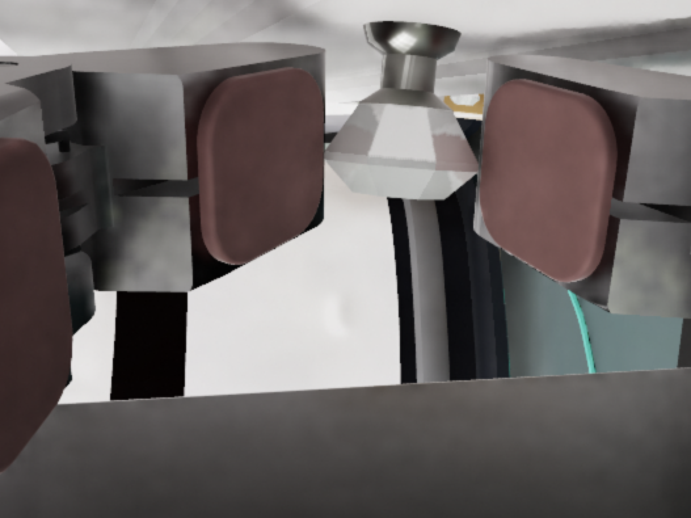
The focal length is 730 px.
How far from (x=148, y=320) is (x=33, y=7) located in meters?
0.954

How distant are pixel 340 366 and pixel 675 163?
1046 millimetres

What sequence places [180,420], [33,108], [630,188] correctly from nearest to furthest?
[33,108] → [630,188] → [180,420]

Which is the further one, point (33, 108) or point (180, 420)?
point (180, 420)

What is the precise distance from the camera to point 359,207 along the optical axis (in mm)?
1203

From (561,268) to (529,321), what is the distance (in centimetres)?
116.9

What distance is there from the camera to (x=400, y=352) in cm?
116.9

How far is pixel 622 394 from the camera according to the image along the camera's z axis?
268 millimetres

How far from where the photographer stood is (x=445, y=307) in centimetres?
119.3

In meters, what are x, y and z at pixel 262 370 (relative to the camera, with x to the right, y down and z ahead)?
(-0.119, 0.161, 1.091)

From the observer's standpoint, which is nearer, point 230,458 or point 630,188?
point 630,188

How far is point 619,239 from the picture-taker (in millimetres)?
105

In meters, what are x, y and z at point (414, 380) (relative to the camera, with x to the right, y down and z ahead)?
(0.111, 0.193, 1.172)

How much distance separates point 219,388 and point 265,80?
0.996 m

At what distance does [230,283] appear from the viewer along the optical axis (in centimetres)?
110.1

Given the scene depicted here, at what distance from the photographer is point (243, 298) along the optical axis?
3.613 feet

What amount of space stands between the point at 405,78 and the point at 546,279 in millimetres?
1119

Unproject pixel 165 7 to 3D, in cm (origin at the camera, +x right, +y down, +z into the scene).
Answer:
(-3.5, -4.9, 14.2)

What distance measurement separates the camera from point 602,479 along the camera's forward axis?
0.647 ft

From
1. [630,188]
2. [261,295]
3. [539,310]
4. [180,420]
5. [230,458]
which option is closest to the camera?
[630,188]

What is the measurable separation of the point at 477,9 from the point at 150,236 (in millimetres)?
59

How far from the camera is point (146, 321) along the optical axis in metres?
1.066

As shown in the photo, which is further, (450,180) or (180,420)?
(180,420)
